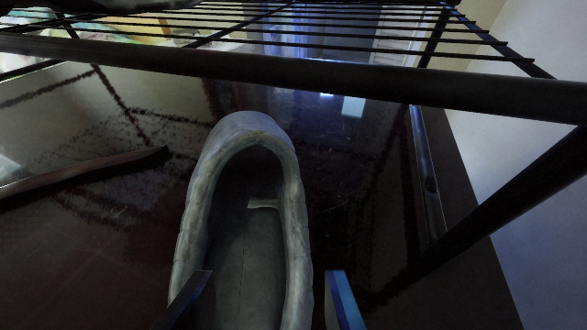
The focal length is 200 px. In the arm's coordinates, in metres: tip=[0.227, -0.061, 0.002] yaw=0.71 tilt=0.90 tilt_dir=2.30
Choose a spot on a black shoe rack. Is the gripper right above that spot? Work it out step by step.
Black shoe rack: at (352, 77)
Where the gripper would land: (280, 313)
Gap right in the image ~ 0.034 m
Gap up in the image ~ 0.061 m
Image right, in the arm's axes = (cos(yaw), sin(yaw)) = (cos(0.71), sin(0.71)) = (0.758, 0.652)
Image up, in the arm's axes = (-sin(yaw), cos(yaw)) = (-0.652, 0.758)
Move = gap right * image right + gap up * image up = 0.034 * (0.758, 0.652) + 0.061 * (-0.652, 0.758) = (-0.014, 0.068) m
New position = tip + move = (0.227, -0.061) + (-0.014, 0.068) = (0.213, 0.007) m
Distance to move = sqrt((-0.014)**2 + 0.068**2) = 0.069 m
Lined up (within 0.02 m)? 0.069 >= 0.02, so no
